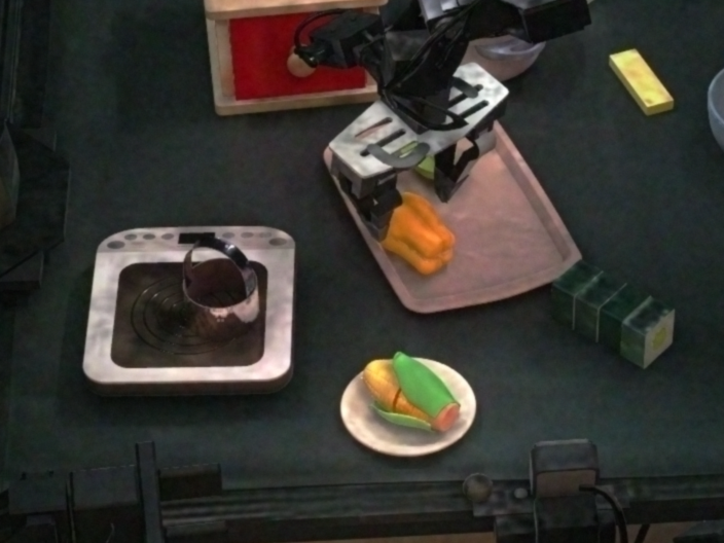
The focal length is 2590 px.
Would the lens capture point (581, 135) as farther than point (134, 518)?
Yes

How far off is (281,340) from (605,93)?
1.373 feet

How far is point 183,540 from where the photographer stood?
152.4 cm

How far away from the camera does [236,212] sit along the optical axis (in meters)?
2.076

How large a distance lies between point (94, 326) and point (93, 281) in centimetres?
5.0

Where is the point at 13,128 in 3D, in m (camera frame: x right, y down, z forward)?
(-0.284, -0.117, 2.116)

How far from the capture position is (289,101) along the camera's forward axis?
2162 mm

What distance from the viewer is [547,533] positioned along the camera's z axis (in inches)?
71.17

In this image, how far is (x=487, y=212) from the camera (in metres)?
2.063

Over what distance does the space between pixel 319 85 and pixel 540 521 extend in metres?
0.507

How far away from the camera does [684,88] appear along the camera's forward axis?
2.175 meters

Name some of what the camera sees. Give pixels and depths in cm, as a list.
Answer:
- yellow block (645, 87): 216.2 cm
- white toy appliance (147, 275): 197.6 cm
- green sushi slice (609, 328): 193.4 cm
- dark green block (637, 345): 192.1 cm
- toy vegetable (402, 393): 187.3 cm

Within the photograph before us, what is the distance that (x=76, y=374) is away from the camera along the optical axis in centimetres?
194.6

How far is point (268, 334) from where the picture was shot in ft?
6.312

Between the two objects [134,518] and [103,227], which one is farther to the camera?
[103,227]

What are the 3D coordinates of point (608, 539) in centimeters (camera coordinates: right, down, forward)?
(17.4, 18.9, 182.9)

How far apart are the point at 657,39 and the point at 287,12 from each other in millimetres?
339

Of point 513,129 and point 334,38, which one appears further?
point 513,129
